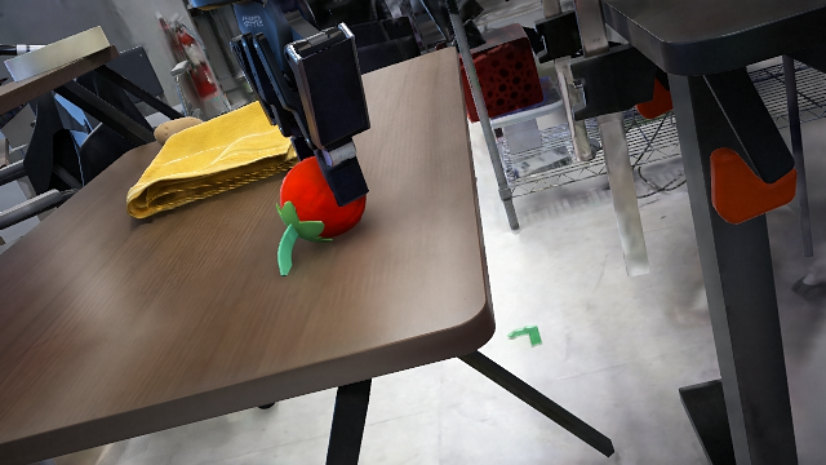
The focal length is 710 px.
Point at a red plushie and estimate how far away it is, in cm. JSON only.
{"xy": [305, 199], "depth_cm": 41.3}
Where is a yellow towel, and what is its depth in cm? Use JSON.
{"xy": [243, 131], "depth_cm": 69.8}
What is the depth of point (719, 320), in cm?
73.6
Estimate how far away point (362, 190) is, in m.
0.420
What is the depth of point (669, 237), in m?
1.713
